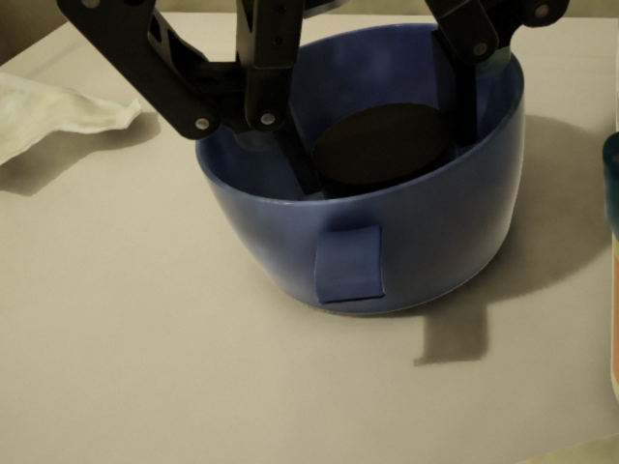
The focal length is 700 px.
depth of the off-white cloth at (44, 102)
About 363 mm from the camera.

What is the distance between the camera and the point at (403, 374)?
The point at (403, 374) sits about 204 mm away.

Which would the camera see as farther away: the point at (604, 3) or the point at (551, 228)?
The point at (604, 3) sits farther back.

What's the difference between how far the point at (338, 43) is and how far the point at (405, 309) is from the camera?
Something like 42 mm.

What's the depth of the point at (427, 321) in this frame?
It's about 217 mm away.

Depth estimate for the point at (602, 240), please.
About 225 mm.

